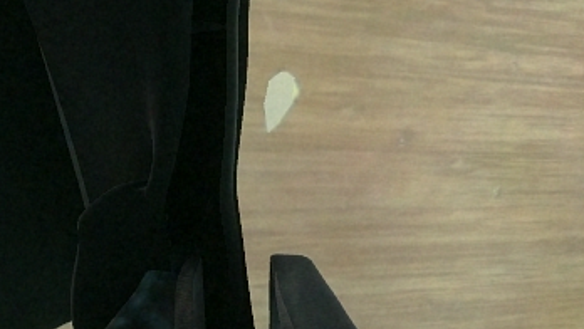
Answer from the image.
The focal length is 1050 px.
Can you tell if the spot at pixel (x=257, y=245) is more than 10 centimeters away from the camera?
Answer:
yes
Can you tell if the spot at pixel (x=408, y=56) is more than 20 centimeters away from the camera?
Answer:
yes
Can you tell if the spot at pixel (x=304, y=145) is more than 70 centimeters away from the camera?
Answer:
no
Can you tell if the spot at pixel (x=99, y=22) is more than 7 centimeters away from the camera?
Answer:
yes
Can you tell if the spot at pixel (x=568, y=12) is more than 60 centimeters away from the camera?
Answer:
no
Can you tell if the spot at pixel (x=469, y=187) is more than 76 centimeters away from the camera?
Answer:
no
What is the distance between the camera and the spot at pixel (x=574, y=224) in cm? Roughly is fine.
Answer:
37
